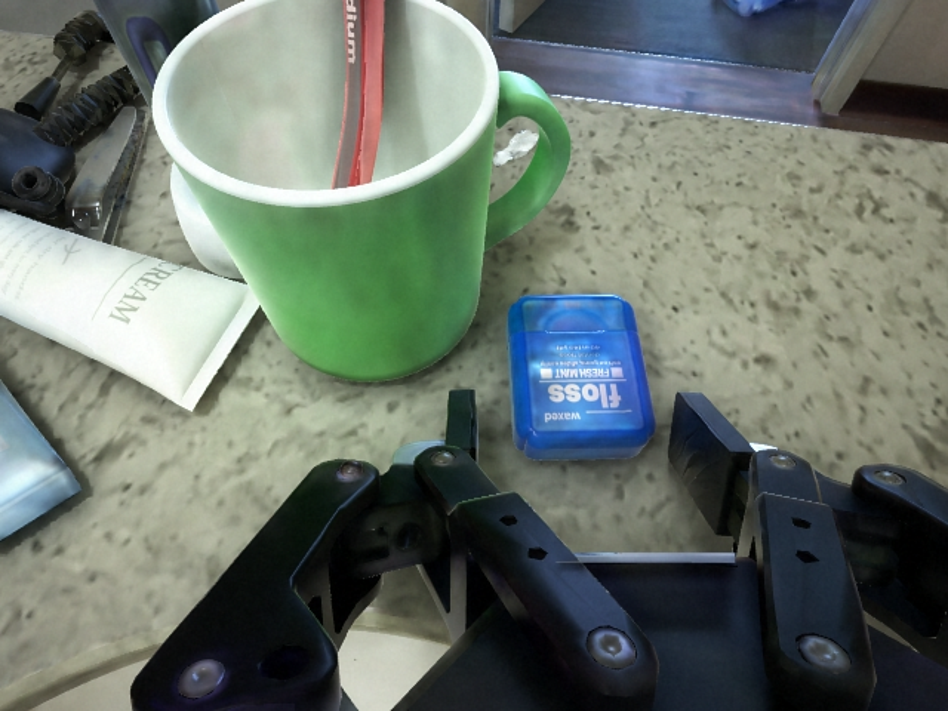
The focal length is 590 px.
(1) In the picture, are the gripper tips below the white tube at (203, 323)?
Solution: yes
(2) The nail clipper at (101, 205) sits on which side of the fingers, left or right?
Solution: left
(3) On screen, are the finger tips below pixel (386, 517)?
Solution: no
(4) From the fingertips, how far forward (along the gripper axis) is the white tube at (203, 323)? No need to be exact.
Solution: 0.02 m
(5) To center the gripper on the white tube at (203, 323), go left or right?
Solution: left
